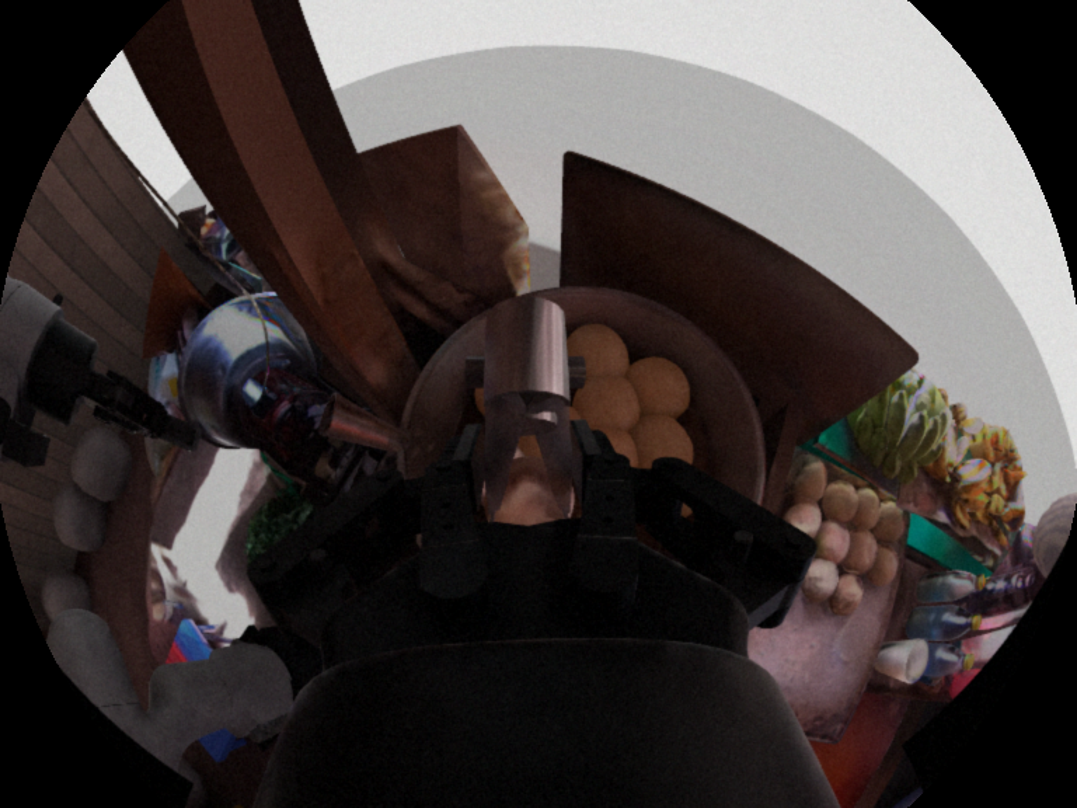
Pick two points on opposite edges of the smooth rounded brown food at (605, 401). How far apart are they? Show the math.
Actual size ≈ 7.3 cm
Opposite edges: (574, 397), (639, 406)
Size in pixels = √((639 - 574)² + (406 - 397)²) = 66 px
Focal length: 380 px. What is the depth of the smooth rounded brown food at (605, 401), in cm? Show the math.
Distance = focal length × actual size / size in pixels = 380 × 7.3 / 66 = 42.0 cm
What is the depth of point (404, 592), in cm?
6.5
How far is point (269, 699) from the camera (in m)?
0.347
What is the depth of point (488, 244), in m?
0.399
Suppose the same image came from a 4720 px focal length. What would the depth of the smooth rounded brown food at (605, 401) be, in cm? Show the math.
Distance = focal length × actual size / size in pixels = 4720 × 7.3 / 66 = 522.1 cm
